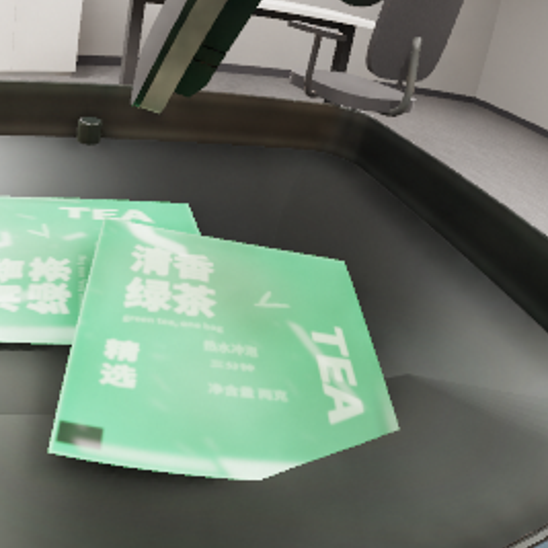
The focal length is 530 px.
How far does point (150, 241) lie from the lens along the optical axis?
169 mm

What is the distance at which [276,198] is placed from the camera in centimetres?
26.1

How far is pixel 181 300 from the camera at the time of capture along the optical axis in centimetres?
15.1

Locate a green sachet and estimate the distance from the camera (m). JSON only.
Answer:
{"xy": [200, 331], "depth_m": 0.144}

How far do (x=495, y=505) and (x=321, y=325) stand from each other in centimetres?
7.5

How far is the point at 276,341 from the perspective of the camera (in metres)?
0.15

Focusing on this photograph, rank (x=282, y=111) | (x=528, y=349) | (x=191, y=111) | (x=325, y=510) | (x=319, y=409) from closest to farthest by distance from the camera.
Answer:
(x=325, y=510), (x=319, y=409), (x=528, y=349), (x=191, y=111), (x=282, y=111)

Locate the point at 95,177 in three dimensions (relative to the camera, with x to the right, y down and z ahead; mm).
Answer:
(-84, -45, 235)

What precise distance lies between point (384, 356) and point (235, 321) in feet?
0.17

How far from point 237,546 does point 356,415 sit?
54 millimetres

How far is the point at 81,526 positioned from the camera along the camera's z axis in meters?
0.09

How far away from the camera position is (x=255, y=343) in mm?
147

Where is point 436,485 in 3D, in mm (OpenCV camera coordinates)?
(40, 53, 120)

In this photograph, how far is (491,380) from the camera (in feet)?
0.54

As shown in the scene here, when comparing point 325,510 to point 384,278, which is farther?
point 384,278

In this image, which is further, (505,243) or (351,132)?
(351,132)

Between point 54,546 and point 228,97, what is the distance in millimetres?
252

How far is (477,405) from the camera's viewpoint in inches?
6.03
